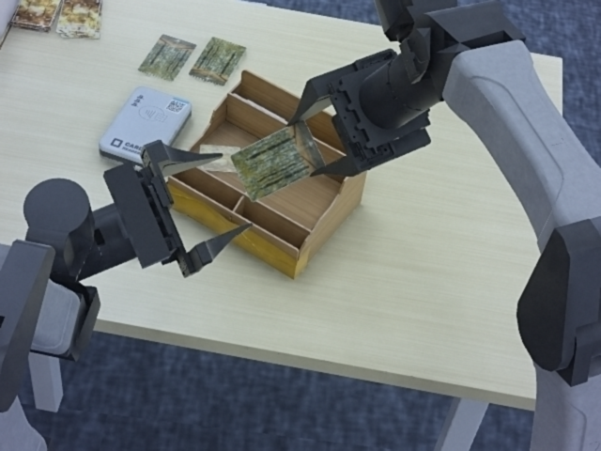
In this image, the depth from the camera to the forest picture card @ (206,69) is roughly 5.1 ft.
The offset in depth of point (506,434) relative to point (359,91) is 3.3 ft.
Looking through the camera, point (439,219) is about 4.7 ft away.
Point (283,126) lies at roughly 4.5 ft from the camera.
